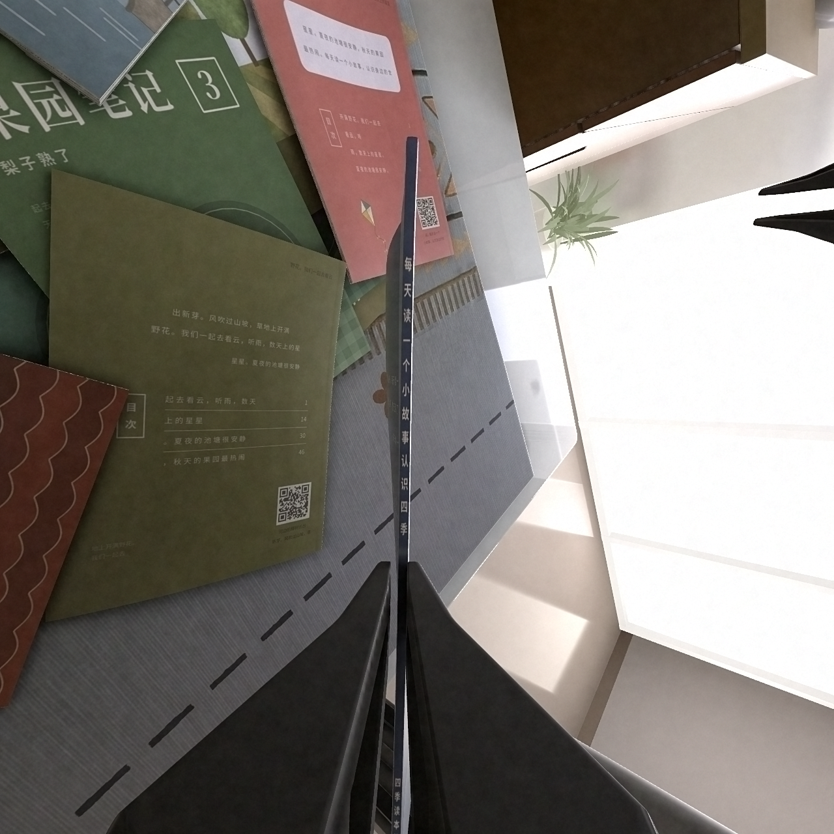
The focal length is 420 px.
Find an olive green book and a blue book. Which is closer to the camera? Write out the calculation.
Olive green book: at (268, 322), depth: about 27.5 cm
Blue book: at (402, 266), depth: about 9.8 cm
Comparison: 9.8 < 27.5
Closer: blue book
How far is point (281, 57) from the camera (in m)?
0.278
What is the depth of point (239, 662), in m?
0.296
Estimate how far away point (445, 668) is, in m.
0.060
